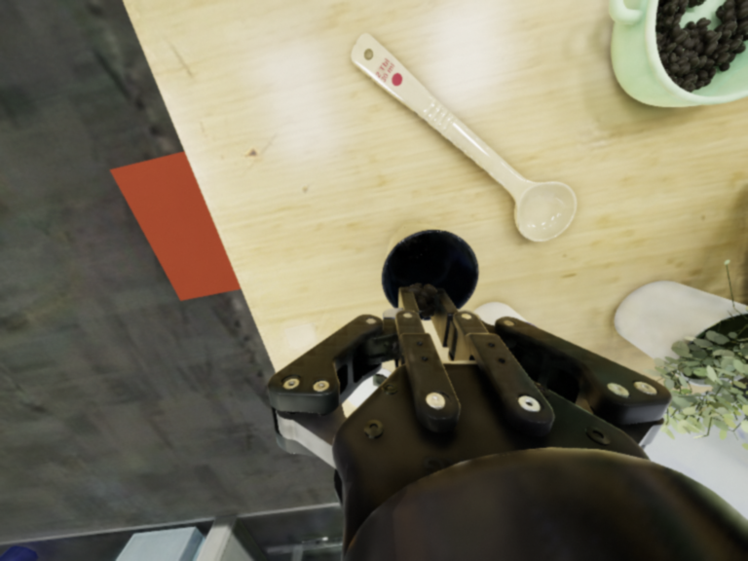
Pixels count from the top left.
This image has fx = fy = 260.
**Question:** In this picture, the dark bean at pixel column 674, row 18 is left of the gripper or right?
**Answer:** right

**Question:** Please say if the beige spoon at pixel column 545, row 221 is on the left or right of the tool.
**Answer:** right

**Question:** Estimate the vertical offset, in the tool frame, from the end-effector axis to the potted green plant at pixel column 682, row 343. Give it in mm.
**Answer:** down: 82 mm

